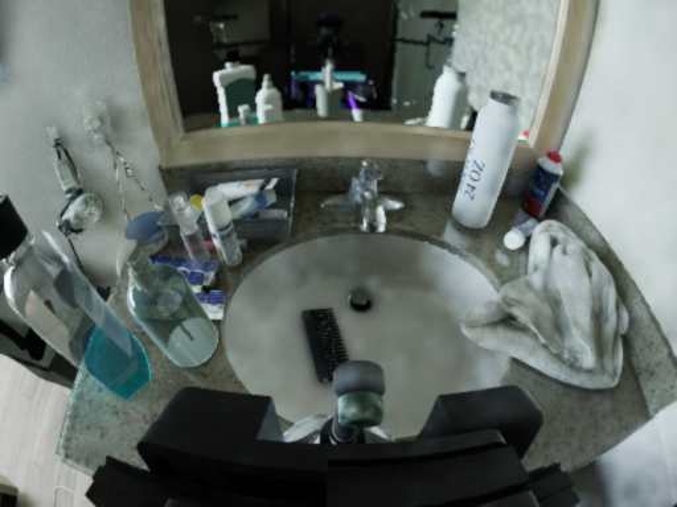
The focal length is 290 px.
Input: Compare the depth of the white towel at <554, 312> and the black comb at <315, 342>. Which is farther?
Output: The black comb
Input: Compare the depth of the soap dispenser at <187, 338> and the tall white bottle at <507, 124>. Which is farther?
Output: The tall white bottle
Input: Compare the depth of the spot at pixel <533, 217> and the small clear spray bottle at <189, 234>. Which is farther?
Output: The spot at pixel <533, 217>
